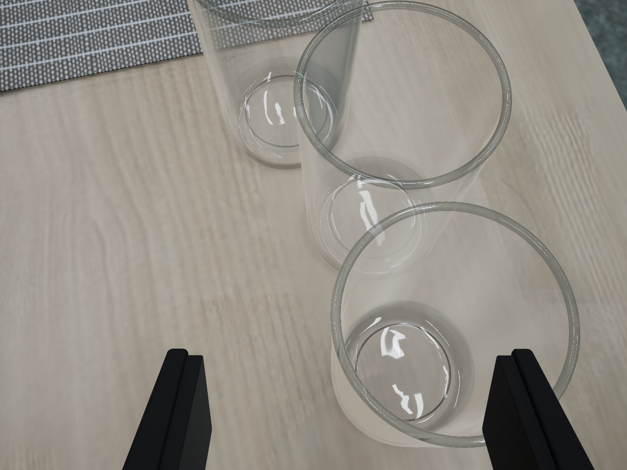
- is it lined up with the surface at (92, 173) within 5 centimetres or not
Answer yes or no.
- no
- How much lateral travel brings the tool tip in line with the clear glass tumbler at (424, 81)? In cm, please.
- Approximately 3.2 centimetres to the right.
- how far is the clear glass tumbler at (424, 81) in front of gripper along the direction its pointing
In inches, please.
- 4.8 inches ahead.
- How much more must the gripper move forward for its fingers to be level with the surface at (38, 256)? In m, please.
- Estimated 0.139 metres.
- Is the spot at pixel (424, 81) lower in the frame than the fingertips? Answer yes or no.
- No.
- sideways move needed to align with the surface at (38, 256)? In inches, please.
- My estimate is 5.1 inches to the left.
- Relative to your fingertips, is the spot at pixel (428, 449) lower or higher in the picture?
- In the picture, the spot at pixel (428, 449) appears lower than the fingertips.
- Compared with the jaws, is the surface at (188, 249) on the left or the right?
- Pretty sure it's left.
